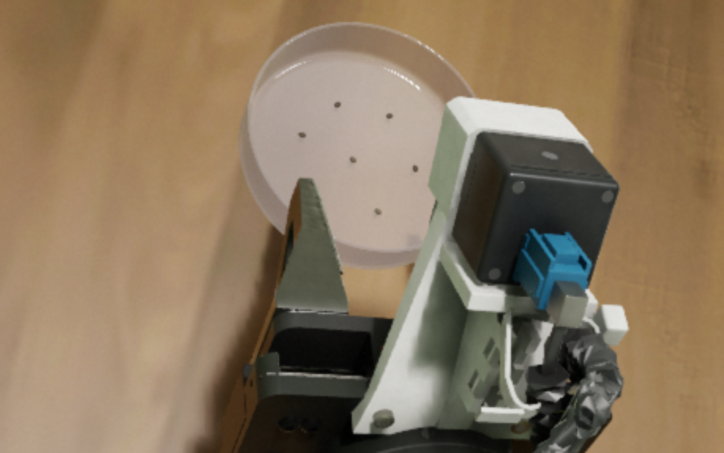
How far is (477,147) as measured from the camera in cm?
30.3

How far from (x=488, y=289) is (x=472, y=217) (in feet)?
0.058

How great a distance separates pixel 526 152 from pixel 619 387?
5.9 centimetres

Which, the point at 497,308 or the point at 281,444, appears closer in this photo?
the point at 497,308

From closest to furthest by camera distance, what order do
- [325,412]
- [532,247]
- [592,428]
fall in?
[592,428]
[532,247]
[325,412]

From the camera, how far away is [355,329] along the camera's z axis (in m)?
0.348

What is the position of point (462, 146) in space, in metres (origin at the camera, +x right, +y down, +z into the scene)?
(0.024, -0.019, 0.307)

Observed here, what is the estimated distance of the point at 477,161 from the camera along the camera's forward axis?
11.88 inches

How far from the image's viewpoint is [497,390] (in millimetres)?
318

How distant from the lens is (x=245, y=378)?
35.1 cm

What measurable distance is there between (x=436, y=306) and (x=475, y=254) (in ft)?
0.096

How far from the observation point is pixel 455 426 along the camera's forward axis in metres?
0.341

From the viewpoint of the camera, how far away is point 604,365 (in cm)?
27.6

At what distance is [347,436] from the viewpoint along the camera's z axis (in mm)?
347

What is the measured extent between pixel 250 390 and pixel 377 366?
0.117 ft

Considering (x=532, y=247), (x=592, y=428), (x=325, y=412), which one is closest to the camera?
(x=592, y=428)

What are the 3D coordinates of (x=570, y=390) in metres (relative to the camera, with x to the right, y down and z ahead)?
(0.047, 0.037, 0.285)

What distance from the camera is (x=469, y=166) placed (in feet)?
1.005

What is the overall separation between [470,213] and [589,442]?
102mm

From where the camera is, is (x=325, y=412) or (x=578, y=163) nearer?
(x=578, y=163)

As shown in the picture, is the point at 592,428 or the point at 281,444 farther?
the point at 281,444

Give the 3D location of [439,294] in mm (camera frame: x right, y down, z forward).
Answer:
(19, 17, 321)

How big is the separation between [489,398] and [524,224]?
5.5 cm
